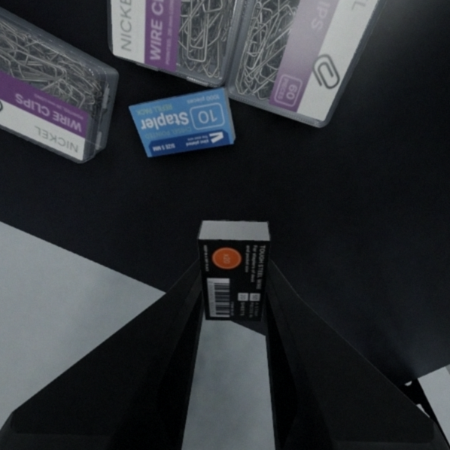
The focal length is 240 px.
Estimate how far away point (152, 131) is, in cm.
12.8
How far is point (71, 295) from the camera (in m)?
0.187
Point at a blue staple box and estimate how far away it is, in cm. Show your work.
Position in the image: (206, 125)
Edge pixels: (138, 132), (231, 114)
Apparent size = sqrt((231 - 138)^2 + (132 - 114)^2) = 95 px
Physical size ≈ 5.2 cm
Distance from the camera = focal length * physical size / apparent size = 240 * 5.2 / 95 = 13.1 cm
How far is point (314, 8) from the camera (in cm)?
8.8
